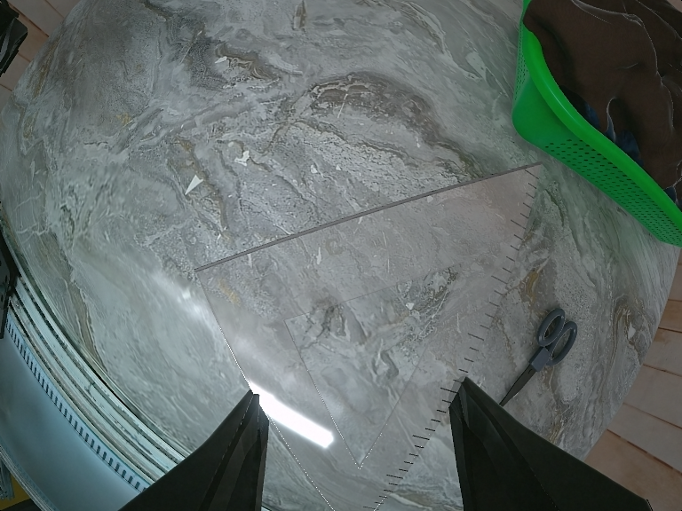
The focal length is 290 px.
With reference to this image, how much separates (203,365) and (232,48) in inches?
11.85

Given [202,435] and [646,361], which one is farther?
[646,361]

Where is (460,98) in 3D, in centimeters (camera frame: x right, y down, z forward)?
(10.9, -14.3, 22.7)

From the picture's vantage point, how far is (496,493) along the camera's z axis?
2.51 inches

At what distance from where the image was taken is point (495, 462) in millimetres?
55

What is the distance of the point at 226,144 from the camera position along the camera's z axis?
225 millimetres

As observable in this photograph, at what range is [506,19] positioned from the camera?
0.757ft

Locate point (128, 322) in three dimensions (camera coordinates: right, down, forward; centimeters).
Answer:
(-20.1, 6.3, 22.1)

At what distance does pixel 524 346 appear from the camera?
0.22 meters

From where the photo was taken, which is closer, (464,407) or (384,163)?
(464,407)

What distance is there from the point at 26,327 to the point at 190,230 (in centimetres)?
31.2

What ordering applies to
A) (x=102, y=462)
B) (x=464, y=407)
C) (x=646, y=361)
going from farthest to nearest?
(x=646, y=361) → (x=102, y=462) → (x=464, y=407)

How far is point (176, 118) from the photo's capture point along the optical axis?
22.5 centimetres

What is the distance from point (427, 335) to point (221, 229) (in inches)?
7.33

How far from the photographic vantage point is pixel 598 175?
191 mm

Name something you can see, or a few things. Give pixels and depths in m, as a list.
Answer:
- green basket (546, 126): 0.174 m
- clear set square (501, 200): 0.086 m
- scissors (551, 341): 0.214 m

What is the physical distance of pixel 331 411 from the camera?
22.0 cm

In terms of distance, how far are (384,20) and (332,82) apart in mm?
101
